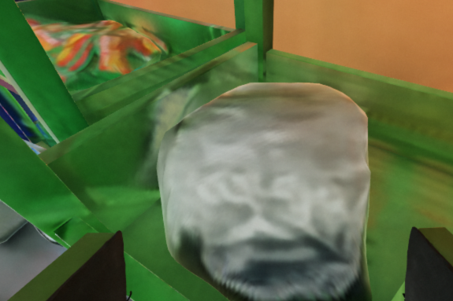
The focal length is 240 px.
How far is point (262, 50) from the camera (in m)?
0.189
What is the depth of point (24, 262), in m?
0.278
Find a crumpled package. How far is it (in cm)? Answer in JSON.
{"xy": [255, 149], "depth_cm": 9.5}
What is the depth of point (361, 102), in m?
0.172
